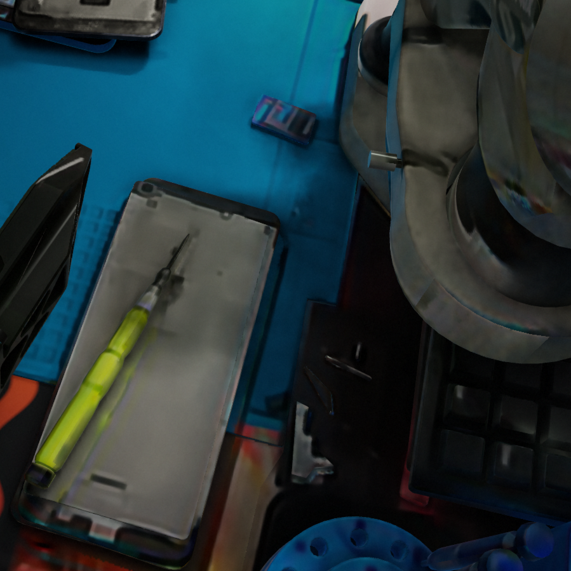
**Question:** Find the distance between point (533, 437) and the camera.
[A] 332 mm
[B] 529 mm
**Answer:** A

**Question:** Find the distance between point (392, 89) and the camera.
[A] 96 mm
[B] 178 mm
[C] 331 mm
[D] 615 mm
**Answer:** C

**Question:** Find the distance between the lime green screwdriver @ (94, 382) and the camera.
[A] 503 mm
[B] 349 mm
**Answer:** B

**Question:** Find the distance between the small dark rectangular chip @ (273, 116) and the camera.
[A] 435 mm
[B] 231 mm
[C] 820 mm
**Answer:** A

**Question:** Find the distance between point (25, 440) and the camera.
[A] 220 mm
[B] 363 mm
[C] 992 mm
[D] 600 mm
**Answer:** B

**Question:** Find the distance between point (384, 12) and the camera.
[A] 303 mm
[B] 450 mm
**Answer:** B

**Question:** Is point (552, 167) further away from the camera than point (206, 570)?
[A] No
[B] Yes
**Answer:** A

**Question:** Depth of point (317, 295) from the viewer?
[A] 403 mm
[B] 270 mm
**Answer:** A

